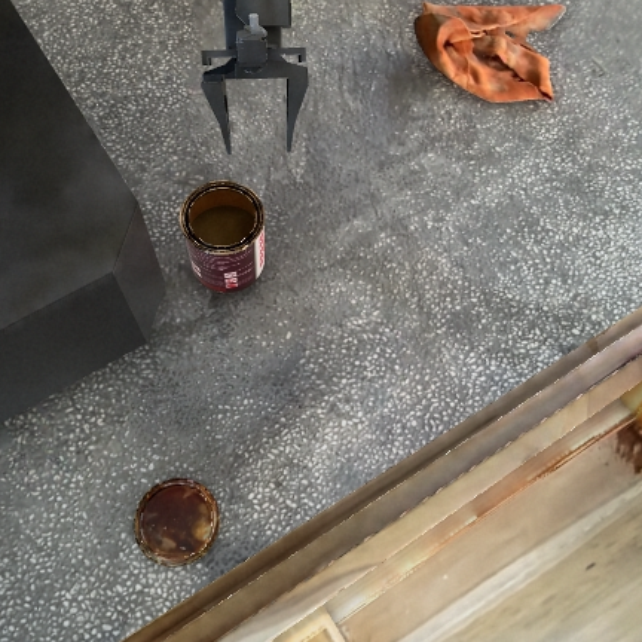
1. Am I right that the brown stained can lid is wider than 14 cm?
No.
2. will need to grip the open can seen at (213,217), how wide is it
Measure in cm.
Approximately 10.3 cm.
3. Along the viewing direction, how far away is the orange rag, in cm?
Approximately 112.2 cm.
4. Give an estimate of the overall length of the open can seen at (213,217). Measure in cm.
Approximately 15.8 cm.
